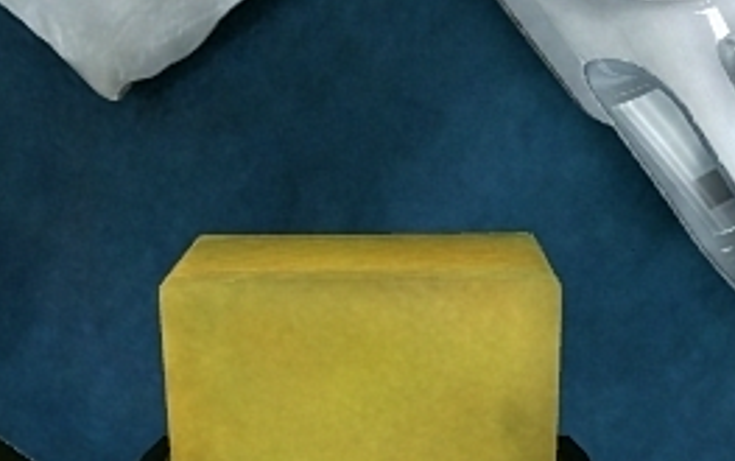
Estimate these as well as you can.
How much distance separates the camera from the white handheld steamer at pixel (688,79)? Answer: 0.152 meters from the camera.
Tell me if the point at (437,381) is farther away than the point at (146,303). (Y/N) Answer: N
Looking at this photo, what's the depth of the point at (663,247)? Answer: Approximately 0.261 meters.
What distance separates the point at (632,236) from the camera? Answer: 0.259 meters or so.
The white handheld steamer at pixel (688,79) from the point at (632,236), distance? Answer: It's about 0.121 meters.
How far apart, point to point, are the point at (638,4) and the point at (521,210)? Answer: About 0.126 meters apart.
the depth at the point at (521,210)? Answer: Close to 0.256 meters.
